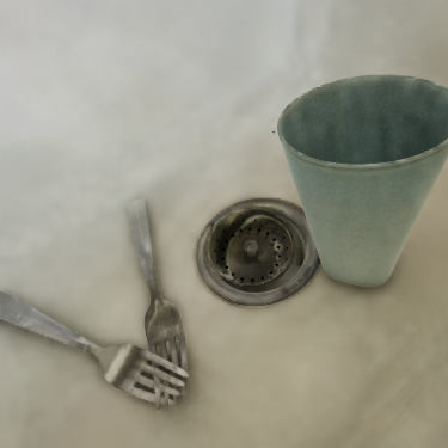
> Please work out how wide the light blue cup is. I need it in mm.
85
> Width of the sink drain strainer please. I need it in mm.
80
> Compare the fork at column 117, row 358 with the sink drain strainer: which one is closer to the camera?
fork
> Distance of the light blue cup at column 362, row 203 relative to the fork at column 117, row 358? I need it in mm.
193
